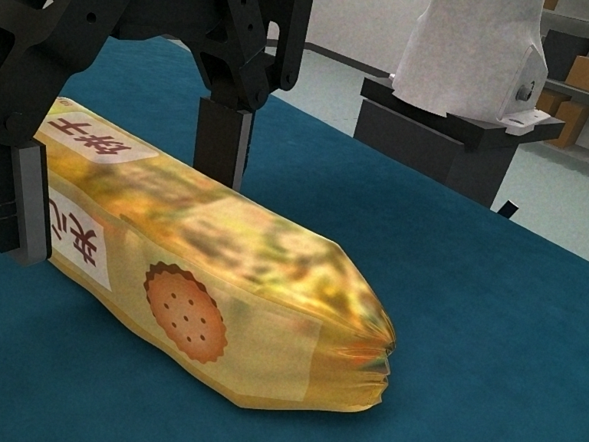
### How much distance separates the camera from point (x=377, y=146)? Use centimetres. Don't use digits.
Fifty-five centimetres.

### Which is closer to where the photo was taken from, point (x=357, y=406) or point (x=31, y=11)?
Point (x=31, y=11).

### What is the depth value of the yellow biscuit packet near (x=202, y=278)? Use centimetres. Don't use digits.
Thirteen centimetres.

